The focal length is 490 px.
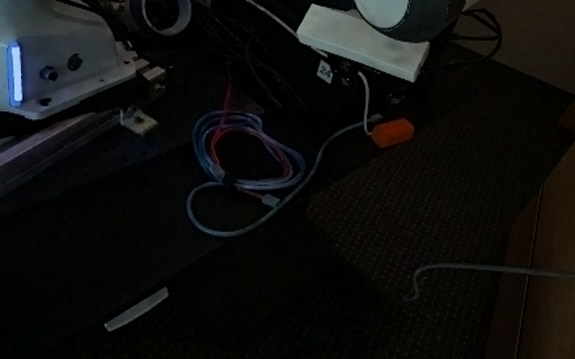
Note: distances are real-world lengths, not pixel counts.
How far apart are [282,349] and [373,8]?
43.31 inches

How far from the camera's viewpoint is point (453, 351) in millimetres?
1400

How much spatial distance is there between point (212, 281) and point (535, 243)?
0.885 m

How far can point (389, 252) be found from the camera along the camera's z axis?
164.0 centimetres

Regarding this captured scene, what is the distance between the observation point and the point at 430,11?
1.178ft

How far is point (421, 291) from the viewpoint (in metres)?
1.541

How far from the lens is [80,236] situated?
1.832 ft

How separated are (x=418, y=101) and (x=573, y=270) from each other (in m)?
0.485

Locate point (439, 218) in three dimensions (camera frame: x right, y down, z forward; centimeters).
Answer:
(57.5, 14.6, 181.7)

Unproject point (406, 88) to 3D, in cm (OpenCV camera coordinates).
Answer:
(15.1, -11.5, 61.3)

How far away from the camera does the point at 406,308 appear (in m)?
1.482

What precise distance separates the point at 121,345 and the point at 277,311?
412 mm

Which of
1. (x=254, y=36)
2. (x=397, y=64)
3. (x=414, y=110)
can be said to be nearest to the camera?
(x=397, y=64)

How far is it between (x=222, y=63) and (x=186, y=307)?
0.723 metres

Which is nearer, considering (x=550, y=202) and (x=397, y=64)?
(x=397, y=64)

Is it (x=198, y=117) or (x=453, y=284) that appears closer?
(x=198, y=117)

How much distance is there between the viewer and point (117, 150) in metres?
0.652

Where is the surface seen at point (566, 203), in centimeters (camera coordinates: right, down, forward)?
(72.8, 6.3, 123.4)

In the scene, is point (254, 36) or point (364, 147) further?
point (254, 36)

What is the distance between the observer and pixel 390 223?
1744 millimetres

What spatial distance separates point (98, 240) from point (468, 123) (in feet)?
7.052

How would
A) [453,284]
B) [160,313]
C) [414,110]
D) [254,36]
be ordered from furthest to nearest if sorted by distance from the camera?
[453,284] → [160,313] → [414,110] → [254,36]

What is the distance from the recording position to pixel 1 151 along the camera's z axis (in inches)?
22.35
